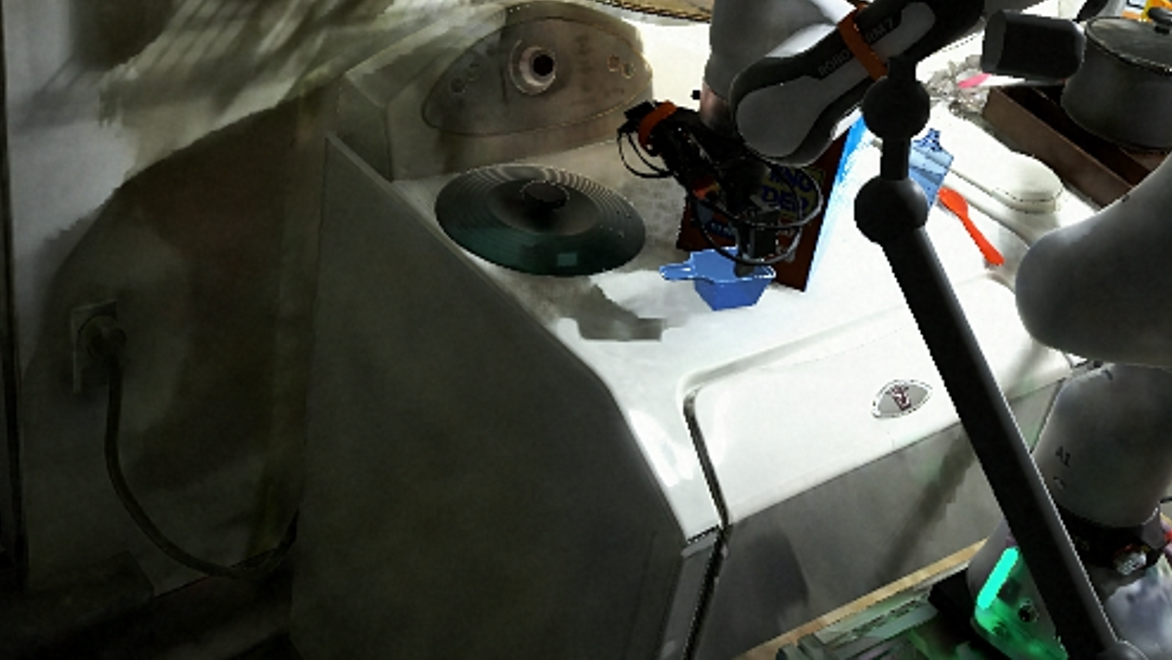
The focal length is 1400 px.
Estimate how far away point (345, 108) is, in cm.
167.7
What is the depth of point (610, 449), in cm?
138.1
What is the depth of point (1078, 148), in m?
1.879
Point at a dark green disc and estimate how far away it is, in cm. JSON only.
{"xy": [513, 200], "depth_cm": 162.1}
